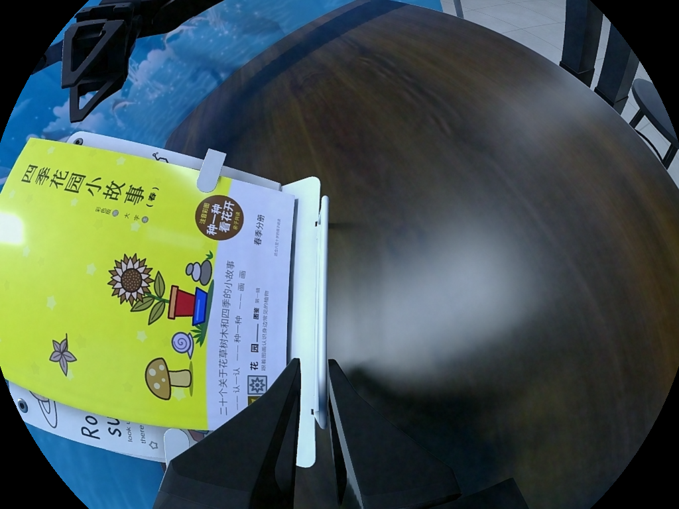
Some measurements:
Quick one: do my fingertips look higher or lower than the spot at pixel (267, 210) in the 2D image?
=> Lower.
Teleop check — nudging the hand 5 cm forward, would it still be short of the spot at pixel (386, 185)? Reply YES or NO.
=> YES.
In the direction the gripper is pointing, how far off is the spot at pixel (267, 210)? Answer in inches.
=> 3.4 in.
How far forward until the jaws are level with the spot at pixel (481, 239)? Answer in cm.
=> 2.7 cm.
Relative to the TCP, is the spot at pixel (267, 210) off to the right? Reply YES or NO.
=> NO.
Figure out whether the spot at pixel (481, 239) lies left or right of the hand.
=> Right.
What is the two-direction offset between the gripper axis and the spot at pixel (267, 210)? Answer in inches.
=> Left: 1.3 in, then up: 2.3 in.
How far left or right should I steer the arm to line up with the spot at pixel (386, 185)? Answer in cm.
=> Right: 4.7 cm.
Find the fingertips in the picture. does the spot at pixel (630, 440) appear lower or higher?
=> Lower.
